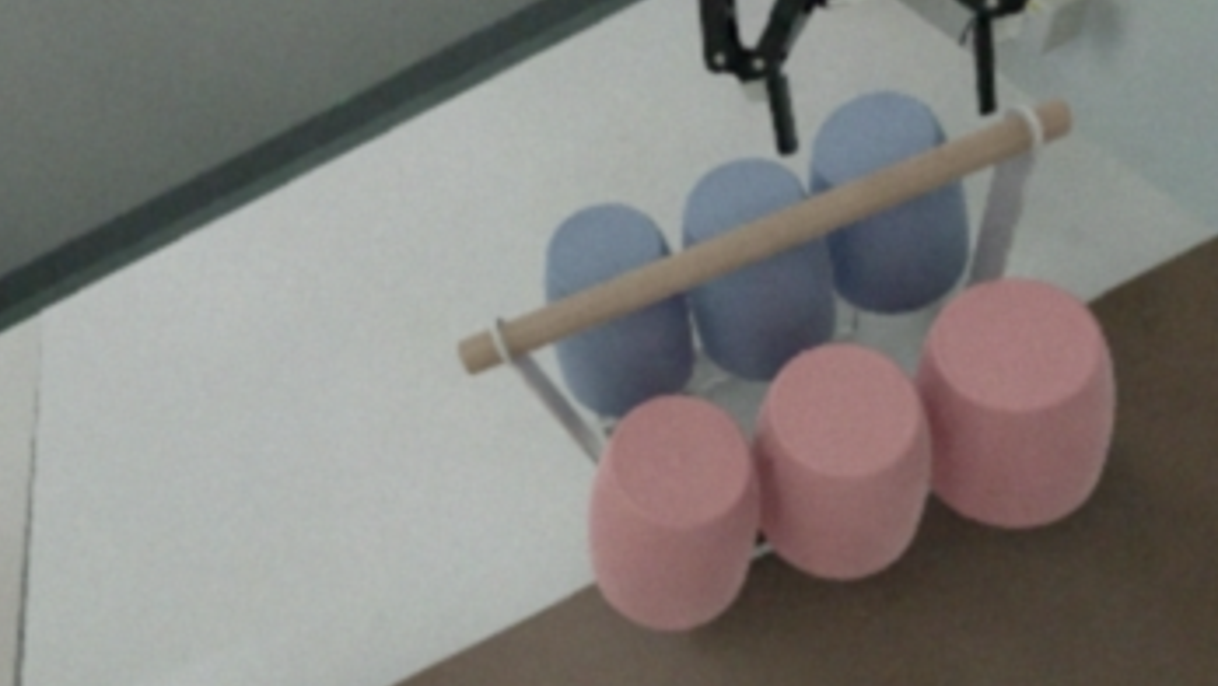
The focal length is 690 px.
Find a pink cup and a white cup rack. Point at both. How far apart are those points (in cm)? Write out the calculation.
Pink cup: pixel (673, 537), depth ~ 23.9 cm
White cup rack: pixel (1023, 148), depth ~ 25.9 cm
Difference in the image plane ~ 19.4 cm
Depth difference = 25.9 - 23.9 = 2.0 cm
Distance = sqrt(difference in the image plane**2 + depth difference**2) = sqrt(19.4**2 + 2.0**2) = 19.5 cm
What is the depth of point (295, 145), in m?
1.93
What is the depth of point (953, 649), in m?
0.33
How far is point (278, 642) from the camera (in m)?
0.42
